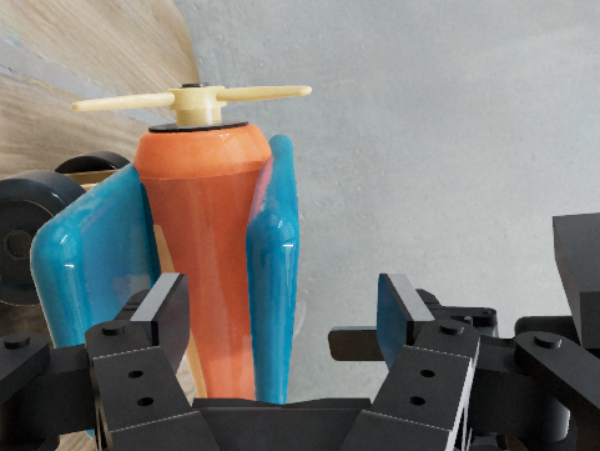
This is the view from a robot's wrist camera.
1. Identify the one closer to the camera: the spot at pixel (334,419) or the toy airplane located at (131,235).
The spot at pixel (334,419), I think.
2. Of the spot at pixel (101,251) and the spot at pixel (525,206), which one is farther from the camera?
I think the spot at pixel (525,206).
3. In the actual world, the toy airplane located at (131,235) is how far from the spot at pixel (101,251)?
Around 42 mm.
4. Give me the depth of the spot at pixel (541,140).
1073 mm.
